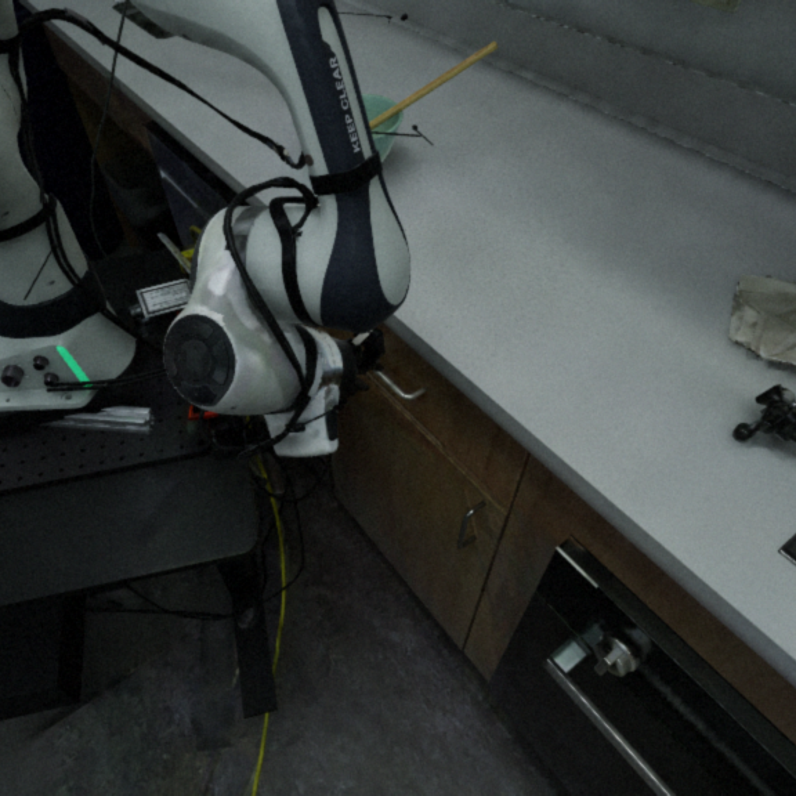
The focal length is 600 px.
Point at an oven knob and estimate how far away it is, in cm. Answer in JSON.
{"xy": [626, 655], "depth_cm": 65.0}
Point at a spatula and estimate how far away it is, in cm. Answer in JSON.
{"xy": [460, 68], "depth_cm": 86.9}
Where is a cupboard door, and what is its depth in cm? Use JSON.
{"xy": [423, 513], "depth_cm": 104.7}
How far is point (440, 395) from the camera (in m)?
0.800
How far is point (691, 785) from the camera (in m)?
0.687
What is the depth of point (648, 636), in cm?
62.0
